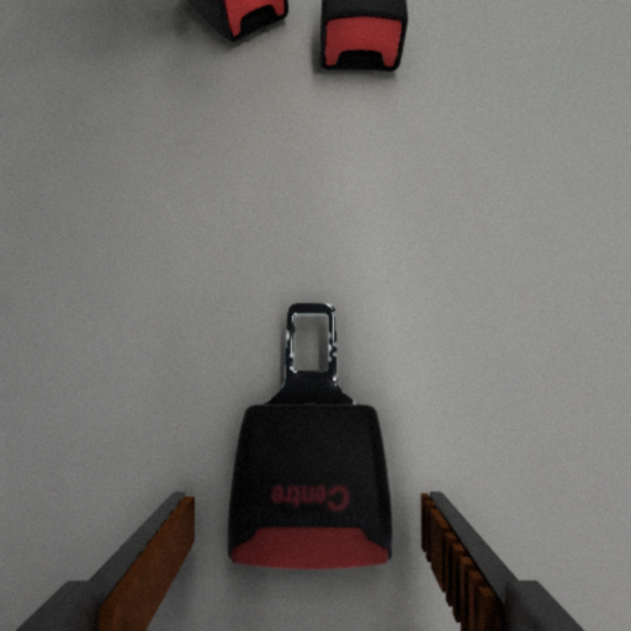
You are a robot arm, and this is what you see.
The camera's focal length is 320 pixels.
Prompt: please estimate depth for pixel (276, 434)
Use a full sentence.
Response: As far as I can tell, pixel (276, 434) is 3.9in from the camera.

Prompt: Check which of pixel (158, 254) and pixel (40, 146) is farther from the camera. Use a full sentence.
Response: Between pixel (40, 146) and pixel (158, 254), the one that lies farther from the camera is pixel (40, 146).

Prompt: Which of pixel (550, 425) and pixel (43, 175) is at the greater distance from the camera? Use a full sentence.
Response: Of the pair pixel (550, 425) and pixel (43, 175), the one farther out is pixel (43, 175).

Prompt: Could you estimate how far pixel (137, 264) is from the camera? Use a full sentence.
Response: From where the picture was taken, pixel (137, 264) is about 6.1in away.

Prompt: What depth would a depth sensor at the camera report for pixel (440, 234)? Tell me briefly.
Response: Along the camera's viewing axis, pixel (440, 234) is 6.3in out.

